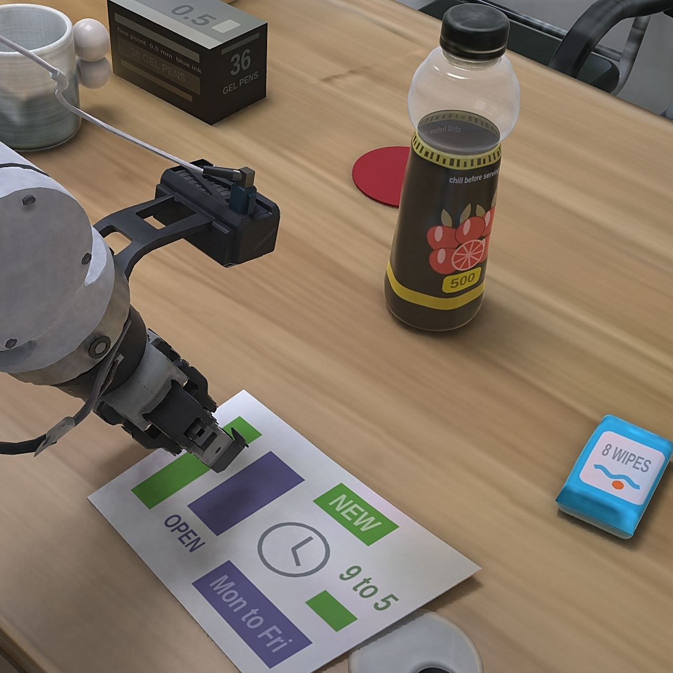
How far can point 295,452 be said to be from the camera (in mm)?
686

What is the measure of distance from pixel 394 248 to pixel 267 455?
0.181 meters

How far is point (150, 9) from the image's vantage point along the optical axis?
967 millimetres

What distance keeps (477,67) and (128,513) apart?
0.343m

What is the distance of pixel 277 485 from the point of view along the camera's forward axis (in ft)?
2.186

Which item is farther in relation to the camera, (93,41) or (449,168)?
(93,41)

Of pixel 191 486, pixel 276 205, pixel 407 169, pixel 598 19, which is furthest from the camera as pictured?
pixel 598 19

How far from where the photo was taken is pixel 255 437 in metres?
0.694

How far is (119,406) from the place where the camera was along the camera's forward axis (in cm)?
54.3

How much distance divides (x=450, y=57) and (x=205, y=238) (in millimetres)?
200

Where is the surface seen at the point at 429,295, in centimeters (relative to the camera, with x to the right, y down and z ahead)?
(6.5, -2.9, 75.8)

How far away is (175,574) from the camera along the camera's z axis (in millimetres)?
613

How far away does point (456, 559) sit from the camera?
623mm

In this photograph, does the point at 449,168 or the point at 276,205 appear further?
the point at 449,168

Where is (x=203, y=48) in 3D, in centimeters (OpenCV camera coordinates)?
(-11.4, -24.8, 92.4)

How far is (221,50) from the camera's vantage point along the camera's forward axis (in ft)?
3.058

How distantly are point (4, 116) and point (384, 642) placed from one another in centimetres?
55.3

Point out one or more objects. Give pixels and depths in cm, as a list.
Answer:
- black box [217,75]: 94.4 cm
- bottle [458,139]: 67.0 cm
- bright blue wipes packet [600,473]: 66.6 cm
